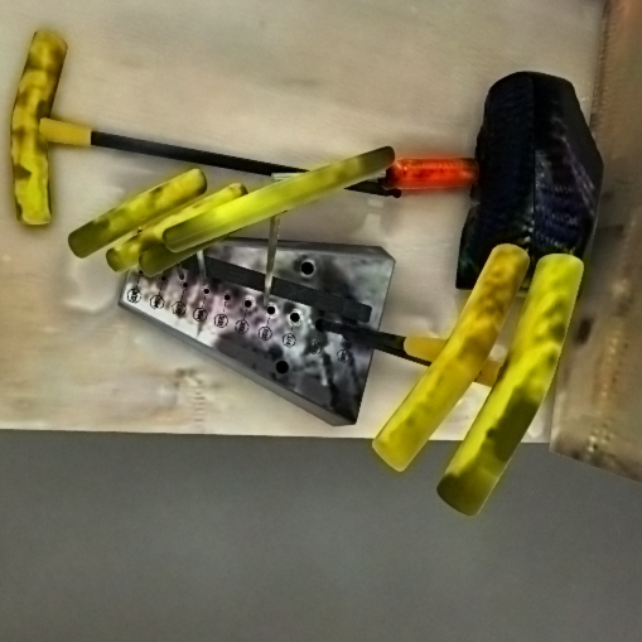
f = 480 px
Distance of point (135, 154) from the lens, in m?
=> 0.342 metres, roughly.
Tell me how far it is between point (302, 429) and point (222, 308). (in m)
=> Straight line: 0.124 metres.
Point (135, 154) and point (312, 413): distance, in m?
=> They're about 0.241 metres apart.
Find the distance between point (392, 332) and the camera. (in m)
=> 0.422 metres or so.
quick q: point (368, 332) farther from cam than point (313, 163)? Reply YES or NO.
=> NO
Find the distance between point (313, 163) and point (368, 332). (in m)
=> Roughly 0.164 metres.
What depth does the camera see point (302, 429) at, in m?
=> I'd estimate 0.396 metres.
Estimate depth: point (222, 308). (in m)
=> 0.348 metres or so.
